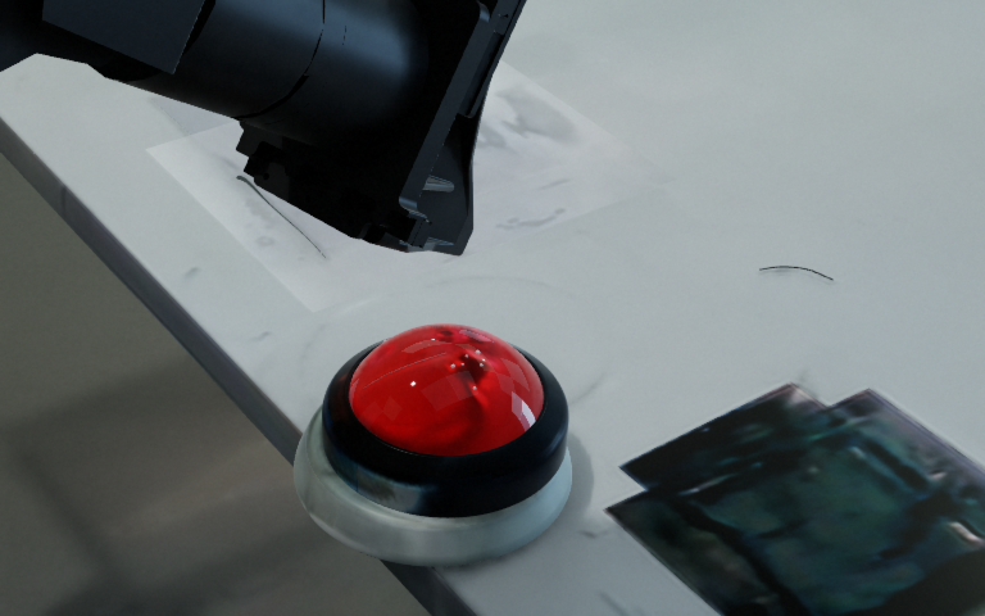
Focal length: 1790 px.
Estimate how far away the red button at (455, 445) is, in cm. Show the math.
Actual span ≈ 11.2 cm
Edge pixels: (299, 445), (566, 445)
Span in the image = 566 - 299 = 267 px
Distance from the camera = focal length · actual span / span in the image = 1790 · 11.2 / 267 = 75.1 cm
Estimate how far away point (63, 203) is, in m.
0.943
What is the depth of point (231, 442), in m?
1.901
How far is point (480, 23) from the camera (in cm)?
56.1
